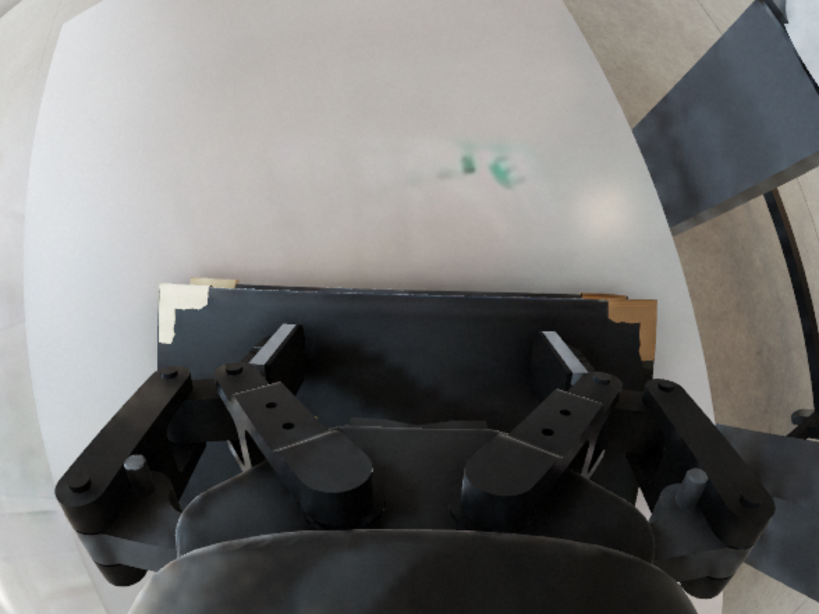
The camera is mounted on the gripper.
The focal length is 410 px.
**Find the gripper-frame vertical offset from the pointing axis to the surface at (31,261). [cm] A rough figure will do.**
Up 3 cm

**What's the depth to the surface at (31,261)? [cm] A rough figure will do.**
18 cm

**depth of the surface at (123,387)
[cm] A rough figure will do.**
18 cm

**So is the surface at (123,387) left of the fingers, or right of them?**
Left

